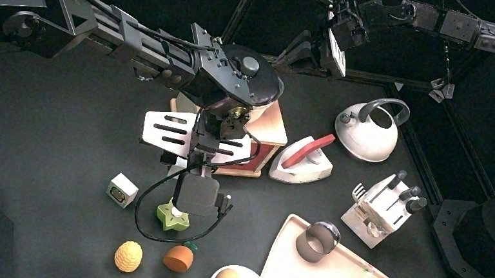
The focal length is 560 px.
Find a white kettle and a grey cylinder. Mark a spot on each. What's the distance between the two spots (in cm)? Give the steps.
White kettle: pixel (367, 124), depth ≈ 108.0 cm
Grey cylinder: pixel (321, 231), depth ≈ 93.5 cm
Difference in the image plane ≈ 21.1 cm
Depth difference = 108.0 - 93.5 = 14.5 cm
Straight-line distance = sqrt(difference in the image plane^2 + depth difference^2) = sqrt(21.1^2 + 14.5^2) = 25.6 cm
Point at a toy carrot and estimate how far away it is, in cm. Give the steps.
Position in the image: (175, 255)
Opposite edges: (171, 269), (189, 242)
Size in pixels = sqrt((189 - 171)^2 + (269 - 242)^2) = 32 px
Physical size ≈ 4.5 cm
Distance from the camera = focal length * physical size / size in pixels = 560 * 4.5 / 32 = 78.8 cm
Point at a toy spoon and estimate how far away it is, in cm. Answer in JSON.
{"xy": [375, 232], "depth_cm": 93.5}
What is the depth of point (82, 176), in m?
0.84
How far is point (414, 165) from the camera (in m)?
1.18
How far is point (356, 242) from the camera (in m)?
0.99
